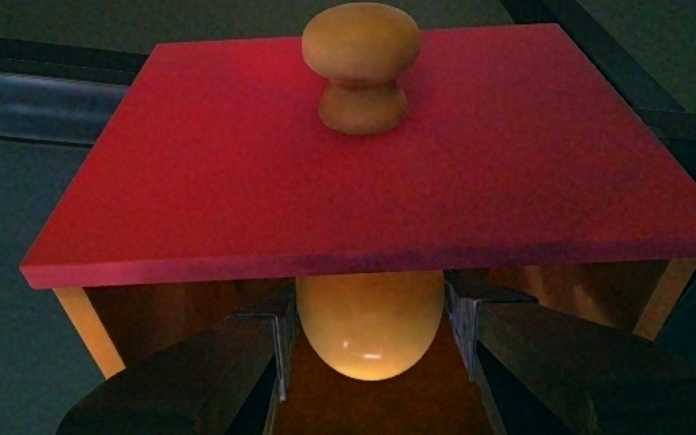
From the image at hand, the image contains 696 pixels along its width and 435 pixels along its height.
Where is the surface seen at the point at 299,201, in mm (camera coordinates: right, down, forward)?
(-8, -3, 93)

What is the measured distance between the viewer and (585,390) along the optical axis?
76 mm

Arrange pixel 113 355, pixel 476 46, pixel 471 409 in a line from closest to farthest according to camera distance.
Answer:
pixel 113 355 → pixel 476 46 → pixel 471 409

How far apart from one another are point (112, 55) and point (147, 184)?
0.113 meters

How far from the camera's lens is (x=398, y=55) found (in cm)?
9.7

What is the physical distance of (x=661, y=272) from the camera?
0.306 ft

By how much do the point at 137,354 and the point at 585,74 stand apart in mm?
120

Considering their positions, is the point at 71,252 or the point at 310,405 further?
the point at 310,405

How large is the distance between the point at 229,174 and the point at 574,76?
0.272ft

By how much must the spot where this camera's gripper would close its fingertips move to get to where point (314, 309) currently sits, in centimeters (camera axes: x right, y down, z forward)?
(-1.5, 0.2, -2.2)

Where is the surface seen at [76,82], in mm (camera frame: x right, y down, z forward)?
(-88, -44, 172)

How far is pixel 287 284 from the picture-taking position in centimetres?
14.9

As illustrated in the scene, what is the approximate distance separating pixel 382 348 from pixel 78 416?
0.067 metres

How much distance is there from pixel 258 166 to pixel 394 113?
0.098 feet

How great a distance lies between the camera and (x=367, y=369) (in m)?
0.128

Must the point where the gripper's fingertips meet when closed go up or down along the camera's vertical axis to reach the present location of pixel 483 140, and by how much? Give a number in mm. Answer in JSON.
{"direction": "up", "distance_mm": 36}

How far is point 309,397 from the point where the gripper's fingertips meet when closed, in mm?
64

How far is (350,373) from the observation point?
13.1 centimetres

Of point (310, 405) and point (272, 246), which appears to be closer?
point (272, 246)

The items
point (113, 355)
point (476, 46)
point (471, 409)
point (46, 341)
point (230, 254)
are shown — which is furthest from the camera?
point (46, 341)

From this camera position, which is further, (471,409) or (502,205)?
(471,409)

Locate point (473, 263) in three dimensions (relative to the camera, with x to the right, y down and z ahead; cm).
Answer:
(2.0, 0.7, 8.5)

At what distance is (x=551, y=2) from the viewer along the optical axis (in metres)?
0.606

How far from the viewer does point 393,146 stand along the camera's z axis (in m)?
0.105

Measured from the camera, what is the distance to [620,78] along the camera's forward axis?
463 millimetres

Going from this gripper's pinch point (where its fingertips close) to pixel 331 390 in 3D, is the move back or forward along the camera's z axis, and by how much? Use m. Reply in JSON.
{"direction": "forward", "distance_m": 0.042}
